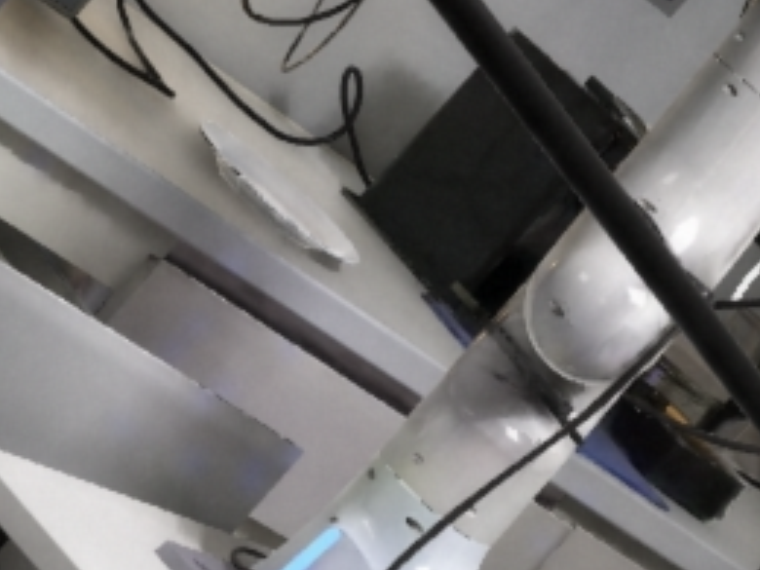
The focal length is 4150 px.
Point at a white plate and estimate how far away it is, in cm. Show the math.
Location: (285, 200)
Edges: (199, 129), (347, 262)
Size in the image = √((347 − 199)² + (262 − 129)²) = 199 px
True size ≈ 17.5 cm
Depth = focal length × true size / size in the image = 4150 × 17.5 / 199 = 364.9 cm
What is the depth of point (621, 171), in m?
3.036
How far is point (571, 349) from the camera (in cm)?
295.2
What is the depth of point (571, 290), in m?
2.950
